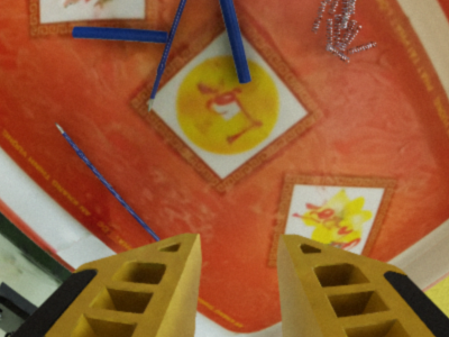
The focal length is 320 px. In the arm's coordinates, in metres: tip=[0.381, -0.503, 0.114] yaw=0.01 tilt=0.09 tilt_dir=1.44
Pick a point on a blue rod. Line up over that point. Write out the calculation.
Blue rod: at (241, 76)
Going straight down, the gripper lands at: (235, 128)
Gap right in the picture ~ 0.003 m
Gap up in the picture ~ 0.031 m
Picture right, in the arm's axes = (cos(yaw), sin(yaw)) = (cos(0.01), sin(0.01)) = (1.000, 0.010)
Picture up, in the arm's axes = (-sin(yaw), cos(yaw)) = (-0.010, 1.000)
Move = gap right * picture right + gap up * picture up = 0.003 * (1.000, 0.010) + 0.031 * (-0.010, 1.000) = (0.003, 0.031) m
Goal = tip + move = (0.381, -0.503) + (0.003, 0.031) = (0.384, -0.472) m
Length of the move = sqrt(0.003**2 + 0.031**2) = 0.031 m
Lined up to begin with (within 0.02 m)? 0.031 >= 0.02, so no
